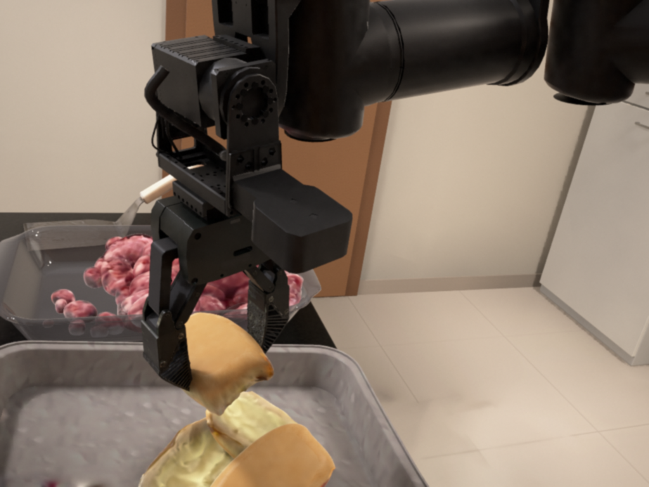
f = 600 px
Hey, which is nearer the camera, point (364,19) or point (476,423)?
Answer: point (364,19)
How far is point (123,4) from where the picture was taken? In cm, please.
Answer: ~212 cm
Report the depth value at point (26,0). In cm, please.
Answer: ~202 cm
Using depth, how far is point (202,21) from point (26,0)? In cm, please.
Answer: ~58 cm
From this vantage point, how far off is point (104,116)? In cm, please.
Answer: ~226 cm
Does point (202,21) appear closer to the camera than point (378,62) in this picture?
Answer: no
Find the real distance, not the image one, between point (123,4) and point (476,423). In cm, please.
Answer: ~196 cm
